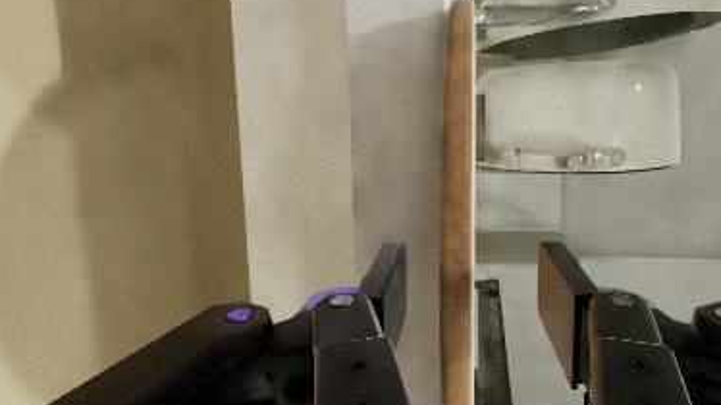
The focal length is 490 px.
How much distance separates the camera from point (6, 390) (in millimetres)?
240

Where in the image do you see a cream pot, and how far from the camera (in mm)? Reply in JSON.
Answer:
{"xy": [571, 101], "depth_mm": 485}

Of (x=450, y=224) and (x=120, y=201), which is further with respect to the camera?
(x=120, y=201)

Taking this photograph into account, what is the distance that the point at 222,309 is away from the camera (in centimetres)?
10.5

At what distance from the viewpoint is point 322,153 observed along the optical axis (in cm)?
22.6

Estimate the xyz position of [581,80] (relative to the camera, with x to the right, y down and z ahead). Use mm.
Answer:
(237, -131, 478)

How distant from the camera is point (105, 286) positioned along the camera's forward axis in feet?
0.94

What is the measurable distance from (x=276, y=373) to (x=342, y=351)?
26 mm

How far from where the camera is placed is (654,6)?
16.19 inches

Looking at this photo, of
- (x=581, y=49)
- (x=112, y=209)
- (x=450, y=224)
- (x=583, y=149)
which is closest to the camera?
(x=450, y=224)

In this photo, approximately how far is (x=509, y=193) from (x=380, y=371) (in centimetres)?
77.2

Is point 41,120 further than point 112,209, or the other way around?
point 112,209

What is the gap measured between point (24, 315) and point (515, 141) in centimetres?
44.7

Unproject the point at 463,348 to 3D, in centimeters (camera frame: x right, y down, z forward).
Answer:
(2.8, 3.7, 13.0)

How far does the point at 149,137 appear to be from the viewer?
1.024ft

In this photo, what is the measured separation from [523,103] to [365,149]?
1.294 feet

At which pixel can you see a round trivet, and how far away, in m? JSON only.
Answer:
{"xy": [459, 101], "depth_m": 0.131}

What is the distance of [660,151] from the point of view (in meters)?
0.49

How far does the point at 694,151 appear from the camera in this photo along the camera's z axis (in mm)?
728
